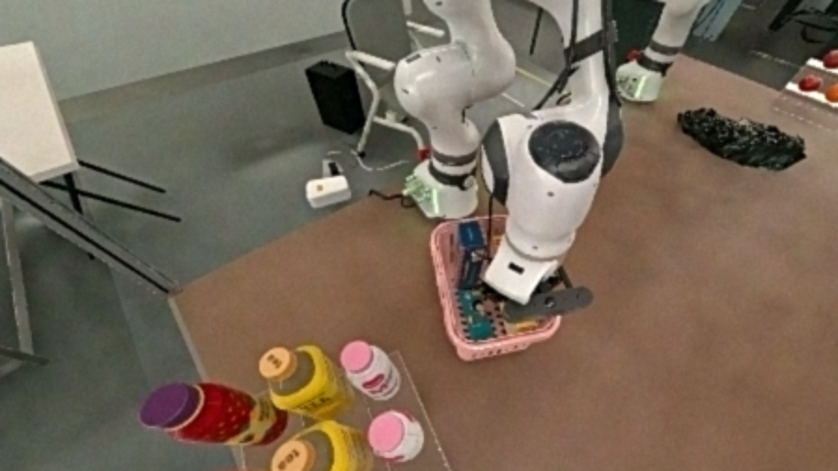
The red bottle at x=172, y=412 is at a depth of 25.3 cm.
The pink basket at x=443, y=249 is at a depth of 67.2 cm.
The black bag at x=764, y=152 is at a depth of 101.2 cm.
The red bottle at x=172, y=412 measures 5.8 cm across.
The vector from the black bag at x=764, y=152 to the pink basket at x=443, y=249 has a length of 118.4 cm.
